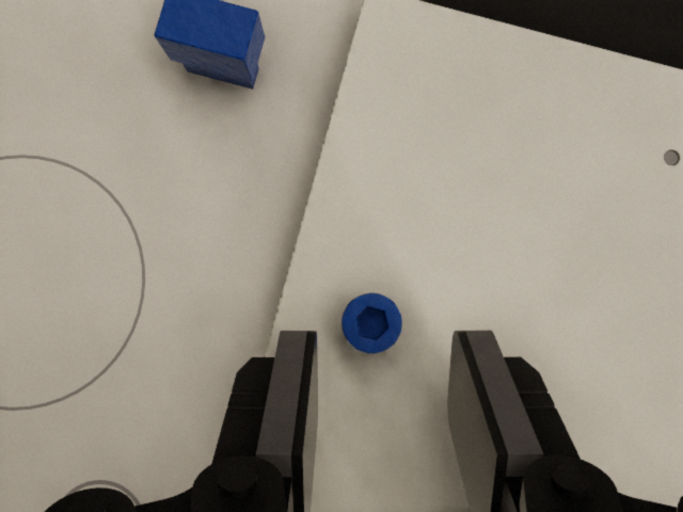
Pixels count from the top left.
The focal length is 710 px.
1. Let me know how far beyond the spot at (x=523, y=424) the spot at (x=107, y=387) sits along the viewing direction. Answer in cm.
about 6.5 cm
2. Give me the range from the camera to the spot at (x=86, y=232). Answer in cm.
about 17.4 cm
3. Find the depth of the spot at (x=145, y=15). Answer in cm.
about 17.9 cm
4. What distance separates the spot at (x=86, y=3) from the camera, in cm?
about 17.9 cm
5. how far is the spot at (x=86, y=3) from the spot at (x=86, y=232) in real life
Answer in cm.
about 5.8 cm
6. What is the distance between the camera and the spot at (x=80, y=188), in cm?
about 17.5 cm
7. Please report the distance between the lens and the spot at (x=190, y=483). Answer in cm.
about 17.0 cm
8. What's the straight distance from the spot at (x=190, y=483) over to the spot at (x=107, y=387), in cm?
about 3.0 cm
